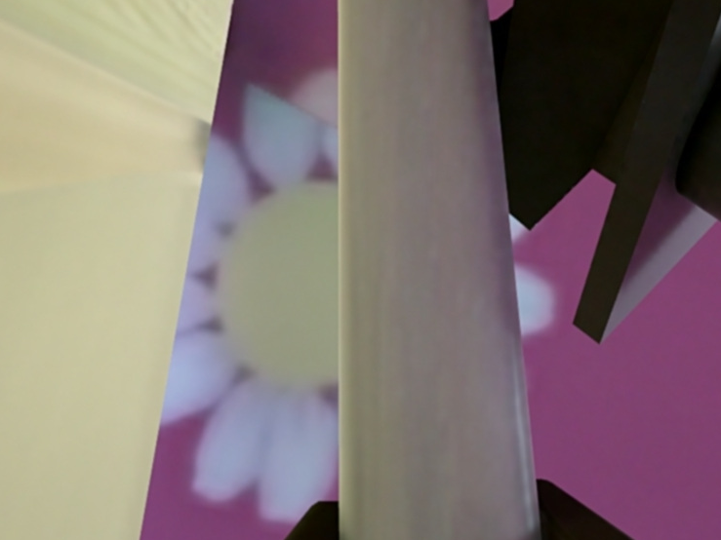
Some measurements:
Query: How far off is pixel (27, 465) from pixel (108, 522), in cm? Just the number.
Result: 10.3
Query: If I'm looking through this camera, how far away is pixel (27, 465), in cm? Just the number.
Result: 33.9
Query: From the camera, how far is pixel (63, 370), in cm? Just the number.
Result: 35.5
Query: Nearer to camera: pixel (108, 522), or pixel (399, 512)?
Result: pixel (399, 512)
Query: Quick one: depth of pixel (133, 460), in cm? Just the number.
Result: 45.2
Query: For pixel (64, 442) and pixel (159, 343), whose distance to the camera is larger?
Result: pixel (159, 343)
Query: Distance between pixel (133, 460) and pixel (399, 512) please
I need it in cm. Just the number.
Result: 36.5
